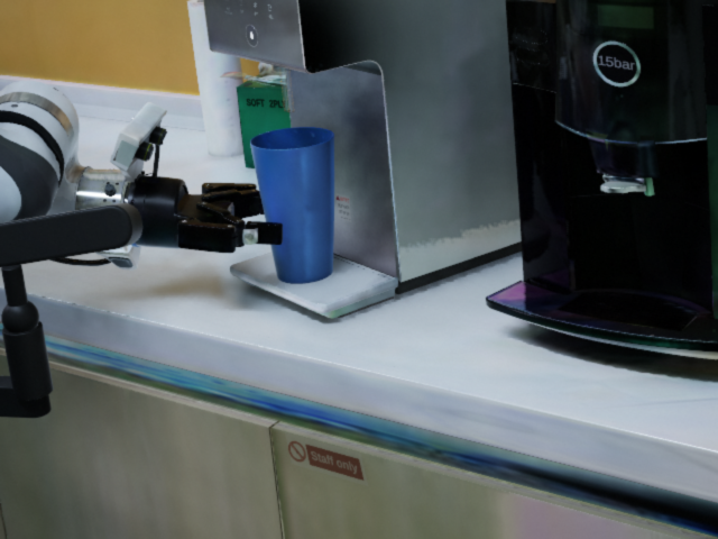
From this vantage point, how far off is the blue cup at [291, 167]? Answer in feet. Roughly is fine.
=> Around 5 feet.
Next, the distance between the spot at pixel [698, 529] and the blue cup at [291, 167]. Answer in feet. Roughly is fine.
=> Around 2 feet.
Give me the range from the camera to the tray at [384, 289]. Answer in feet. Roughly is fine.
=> Around 5 feet.
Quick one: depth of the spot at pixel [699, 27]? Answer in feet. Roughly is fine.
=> Around 4 feet.
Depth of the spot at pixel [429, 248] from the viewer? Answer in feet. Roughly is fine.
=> Around 5 feet.
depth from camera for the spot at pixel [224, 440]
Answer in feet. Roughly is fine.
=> Around 5 feet.
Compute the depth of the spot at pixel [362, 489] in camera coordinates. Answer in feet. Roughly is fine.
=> Around 5 feet.
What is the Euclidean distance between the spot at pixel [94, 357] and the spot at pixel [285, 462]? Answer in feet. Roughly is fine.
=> Around 1 foot.
